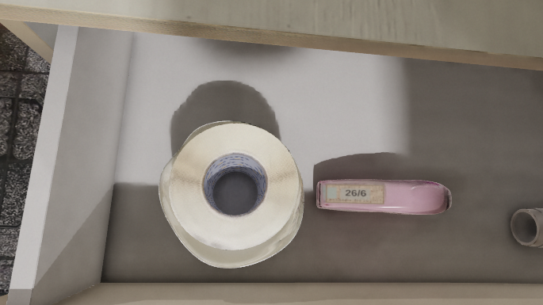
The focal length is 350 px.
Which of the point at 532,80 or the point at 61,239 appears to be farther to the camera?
the point at 532,80

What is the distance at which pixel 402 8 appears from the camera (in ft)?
0.63

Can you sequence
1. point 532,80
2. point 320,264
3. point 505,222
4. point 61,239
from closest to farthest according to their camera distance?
point 61,239
point 320,264
point 505,222
point 532,80

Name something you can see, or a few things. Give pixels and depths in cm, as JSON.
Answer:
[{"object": "pink stapler", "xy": [365, 196], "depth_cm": 27.6}]

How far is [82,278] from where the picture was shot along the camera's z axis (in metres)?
0.25

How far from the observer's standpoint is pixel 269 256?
8.68 inches

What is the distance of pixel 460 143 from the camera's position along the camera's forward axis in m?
0.34

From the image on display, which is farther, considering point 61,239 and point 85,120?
point 85,120

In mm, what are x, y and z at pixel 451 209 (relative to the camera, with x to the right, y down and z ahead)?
(171, 54, 324)

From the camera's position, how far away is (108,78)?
27.3 cm

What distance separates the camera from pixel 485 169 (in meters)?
0.34

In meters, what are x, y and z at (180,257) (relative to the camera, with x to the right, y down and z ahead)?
(-0.076, 0.087, 0.293)

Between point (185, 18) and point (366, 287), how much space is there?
0.791 ft

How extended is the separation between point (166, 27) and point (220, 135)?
7.3 centimetres

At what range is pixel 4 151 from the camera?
118.3 centimetres

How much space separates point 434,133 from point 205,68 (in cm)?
23.1

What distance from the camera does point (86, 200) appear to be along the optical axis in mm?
248

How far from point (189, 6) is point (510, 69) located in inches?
13.70
